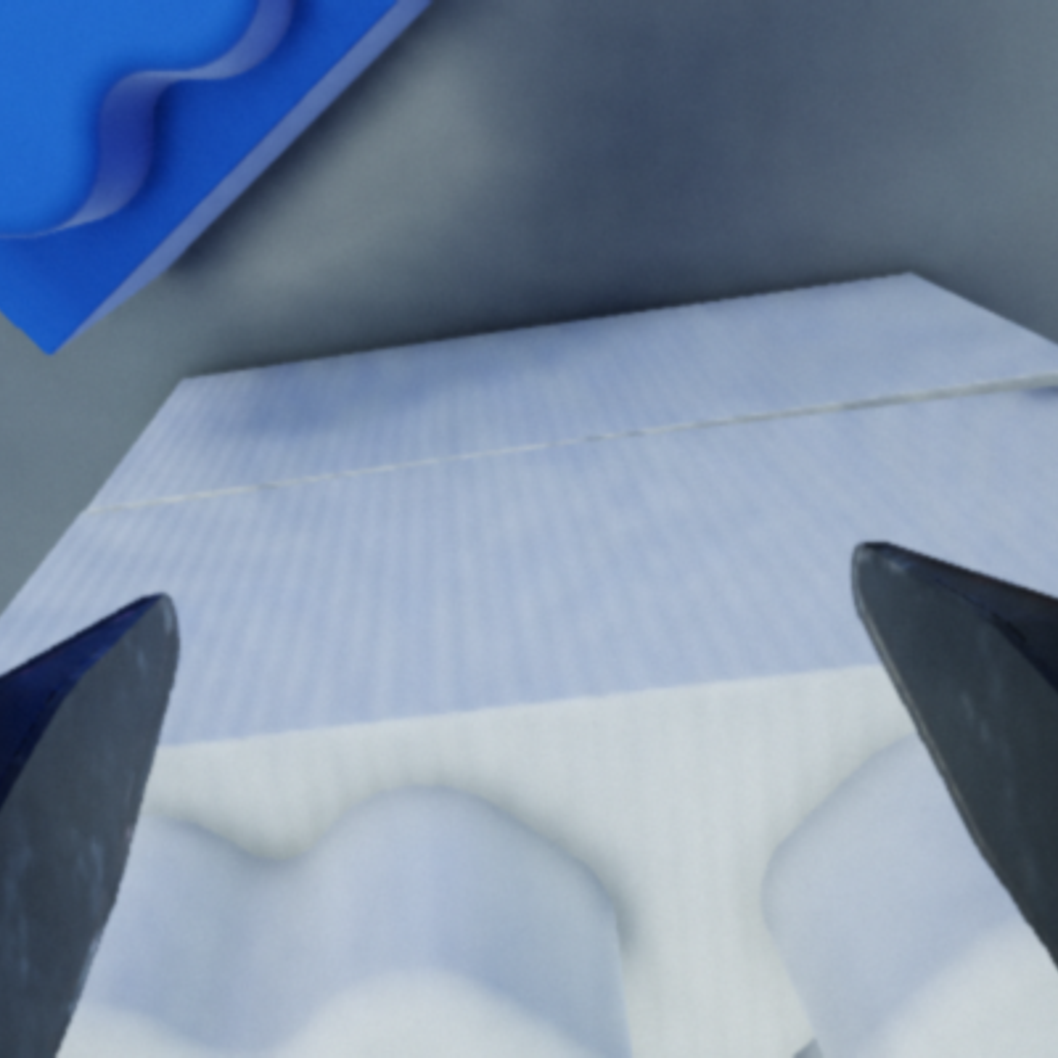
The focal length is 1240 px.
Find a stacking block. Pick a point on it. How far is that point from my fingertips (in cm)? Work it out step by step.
Where the fingertips would meet: pixel (508, 579), depth ≈ 13.5 cm
Stacking block: pixel (733, 363), depth ≈ 41.0 cm
Forward = object depth − fingertip depth = 41.0 − 13.5 = 27.5 cm
Right of the fingertips ≈ 9.2 cm
Down from the fingertips ≈ -6.0 cm
Distance = √(forward² + right² + down²) = √(27.5² + 9.2² + (-6.0)²) = 29.6 cm
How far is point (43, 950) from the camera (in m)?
0.088
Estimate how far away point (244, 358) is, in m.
0.507
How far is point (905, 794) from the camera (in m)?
0.213
